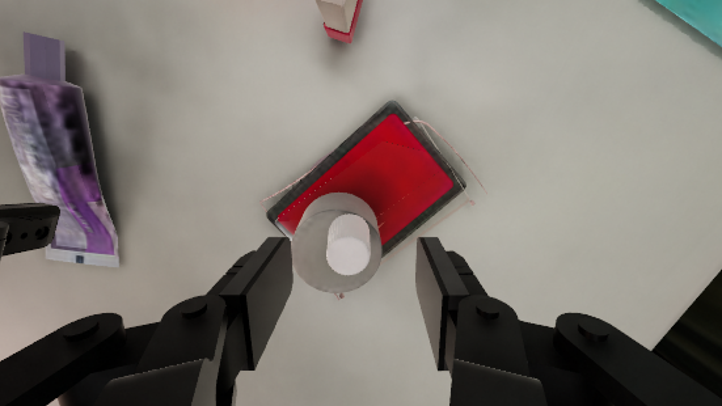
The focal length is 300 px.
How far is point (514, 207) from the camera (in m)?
0.23
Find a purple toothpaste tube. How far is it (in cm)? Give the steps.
Location: (53, 169)
Endpoints: (24, 31), (82, 263)
Apparent size = √((82 − 24)² + (263 − 31)²) = 239 px
Physical size ≈ 15.9 cm
Distance = focal length × physical size ÷ apparent size = 300 × 15.9 ÷ 239 = 20.0 cm
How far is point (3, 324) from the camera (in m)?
0.24
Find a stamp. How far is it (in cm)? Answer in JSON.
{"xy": [340, 13], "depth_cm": 14.8}
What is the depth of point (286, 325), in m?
0.25
